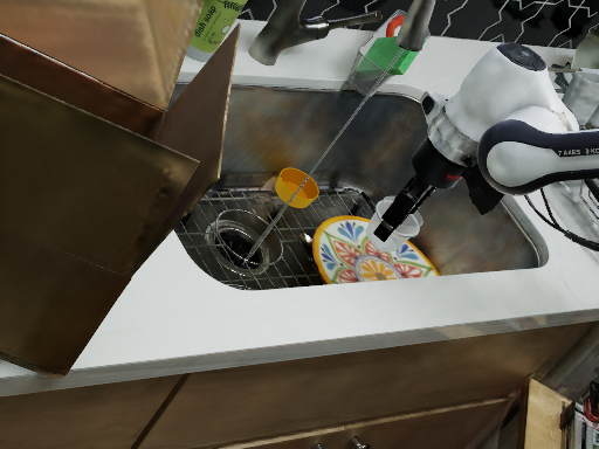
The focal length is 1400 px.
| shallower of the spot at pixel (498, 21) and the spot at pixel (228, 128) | spot at pixel (228, 128) |
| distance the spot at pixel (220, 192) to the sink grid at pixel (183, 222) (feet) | 0.3 |
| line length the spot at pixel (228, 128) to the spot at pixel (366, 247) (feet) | 1.1 |
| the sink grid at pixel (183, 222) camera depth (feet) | 7.3 |
